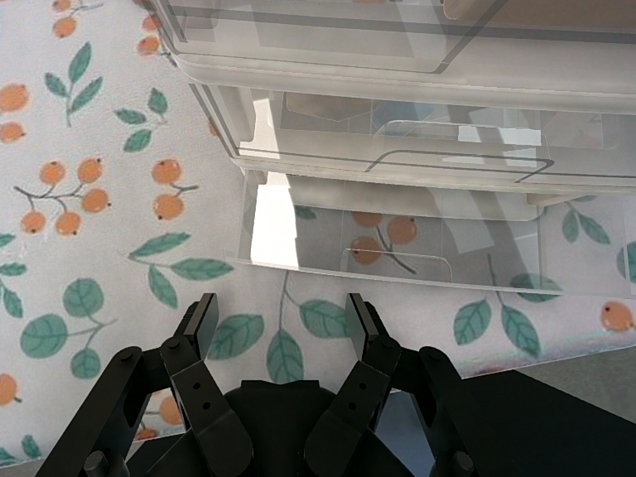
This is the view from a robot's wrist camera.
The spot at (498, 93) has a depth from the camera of 71 mm.
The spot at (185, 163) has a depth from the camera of 186 mm.
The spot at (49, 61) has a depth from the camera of 184 mm.
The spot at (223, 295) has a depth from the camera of 175 mm.
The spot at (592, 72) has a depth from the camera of 72 mm.
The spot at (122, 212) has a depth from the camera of 175 mm.
